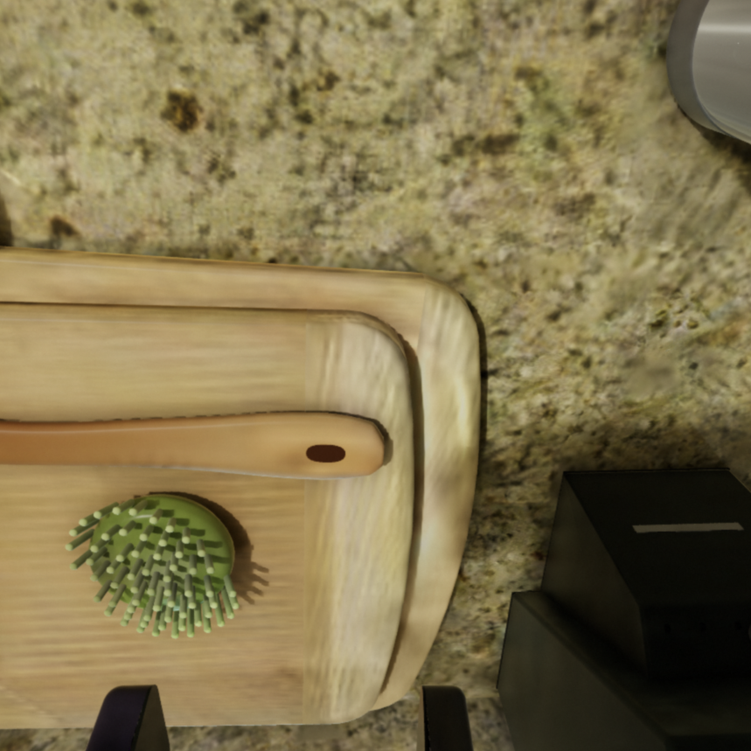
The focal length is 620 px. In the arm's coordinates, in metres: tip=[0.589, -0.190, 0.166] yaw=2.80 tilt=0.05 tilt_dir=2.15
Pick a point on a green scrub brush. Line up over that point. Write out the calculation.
Green scrub brush: at (177, 554)
Spot straight below the gripper: (315, 282)
Gap right in the image ~ -0.065 m
Gap up in the image ~ -0.111 m
Image right, in the arm's axes = (cos(yaw), sin(yaw)) = (cos(2.80), sin(2.80)) = (-0.942, 0.335)
Image up, in the arm's axes = (-sin(yaw), cos(yaw)) = (-0.335, -0.942)
Move = gap right * image right + gap up * image up = -0.065 * (-0.942, 0.335) + (-0.111) * (-0.335, -0.942) = (0.098, 0.083) m
Goal = tip + move = (0.589, -0.190) + (0.098, 0.083) = (0.687, -0.107) m
Length of the move = sqrt(0.098**2 + 0.083**2) = 0.128 m
Lined up already (within 0.02 m)? 0.128 >= 0.02, so no
